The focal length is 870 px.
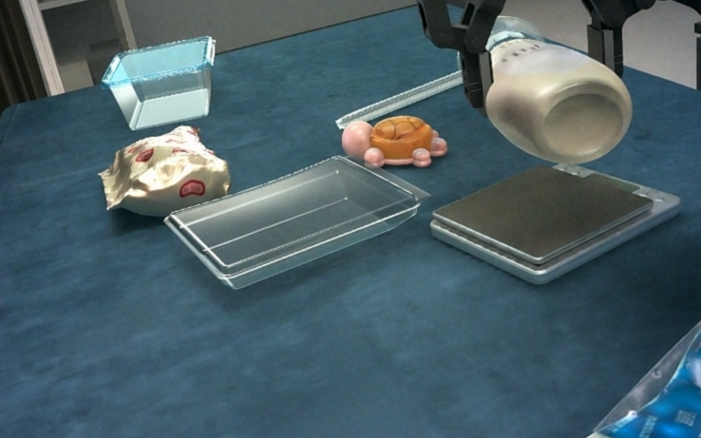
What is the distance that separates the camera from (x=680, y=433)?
303 millimetres

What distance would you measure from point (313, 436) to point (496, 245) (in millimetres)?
170

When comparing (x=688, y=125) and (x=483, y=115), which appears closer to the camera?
(x=483, y=115)

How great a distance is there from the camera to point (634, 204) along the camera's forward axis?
0.52 m

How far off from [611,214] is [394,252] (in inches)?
5.33

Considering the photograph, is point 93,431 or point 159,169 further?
point 159,169

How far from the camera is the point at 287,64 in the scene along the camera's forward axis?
3.429 feet

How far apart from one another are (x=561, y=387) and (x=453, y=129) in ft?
1.22

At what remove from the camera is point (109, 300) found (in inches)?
22.22

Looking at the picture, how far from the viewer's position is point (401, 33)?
1.09 m

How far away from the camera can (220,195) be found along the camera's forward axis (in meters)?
0.66

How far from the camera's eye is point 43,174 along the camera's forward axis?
82.1 centimetres

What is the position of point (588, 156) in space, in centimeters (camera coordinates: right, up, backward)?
(12.4, 3.3, -45.3)

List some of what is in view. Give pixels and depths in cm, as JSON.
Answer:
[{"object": "gold wrapped package", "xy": [146, 181], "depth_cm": 63.8}, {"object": "clear plastic container", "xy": [294, 223], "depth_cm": 54.7}, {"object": "clear food container", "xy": [177, 104], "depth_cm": 88.8}, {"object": "beige bottle", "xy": [530, 77], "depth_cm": 45.7}, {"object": "clear wrapped straw", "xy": [365, 113], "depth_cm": 79.4}, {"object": "silver kitchen scale", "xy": [524, 227], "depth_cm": 52.0}]

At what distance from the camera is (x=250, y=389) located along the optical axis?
448 mm

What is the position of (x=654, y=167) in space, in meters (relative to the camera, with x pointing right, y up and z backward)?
(0.213, 0.036, -0.608)

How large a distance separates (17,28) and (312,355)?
890mm

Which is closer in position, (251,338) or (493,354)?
(493,354)
